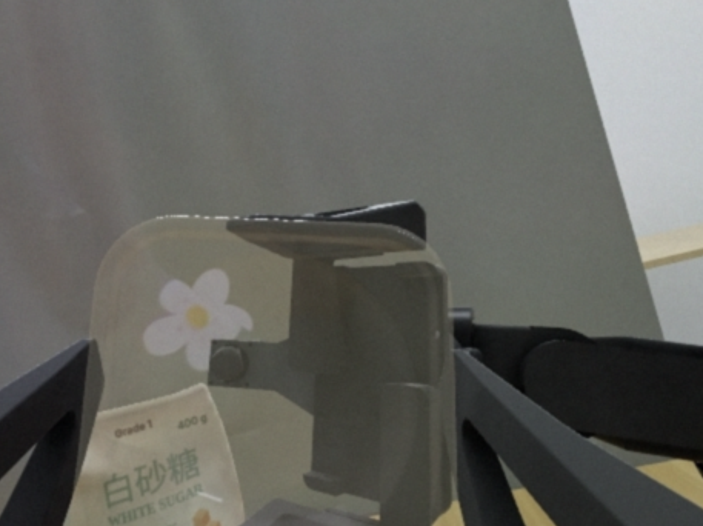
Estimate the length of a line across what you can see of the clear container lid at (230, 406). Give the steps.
Real size ≈ 7.8 cm
Edge pixels: (83, 406), (454, 406)
Apparent size = 454 - 83 = 371 px
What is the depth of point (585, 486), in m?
0.061
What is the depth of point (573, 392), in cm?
24.0
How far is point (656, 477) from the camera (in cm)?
44.3
